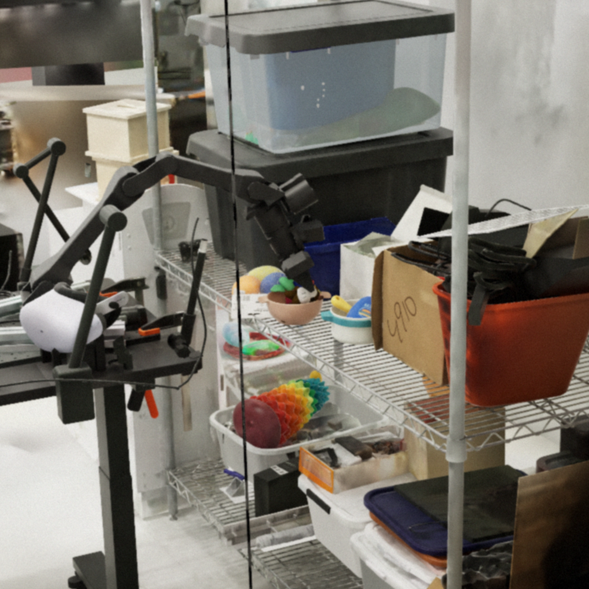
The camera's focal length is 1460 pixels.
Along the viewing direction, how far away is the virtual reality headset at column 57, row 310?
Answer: 8.8 feet
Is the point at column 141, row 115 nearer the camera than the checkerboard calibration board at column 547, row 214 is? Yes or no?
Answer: No
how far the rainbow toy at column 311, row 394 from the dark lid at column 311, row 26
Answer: 3.3 feet
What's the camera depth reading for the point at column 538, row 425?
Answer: 13.7 feet
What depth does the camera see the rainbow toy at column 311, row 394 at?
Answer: 12.2 feet
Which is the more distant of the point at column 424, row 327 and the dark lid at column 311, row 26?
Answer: The dark lid at column 311, row 26
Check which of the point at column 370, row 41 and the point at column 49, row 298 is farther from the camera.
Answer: The point at column 370, row 41
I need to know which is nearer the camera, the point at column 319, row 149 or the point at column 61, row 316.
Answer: The point at column 61, row 316
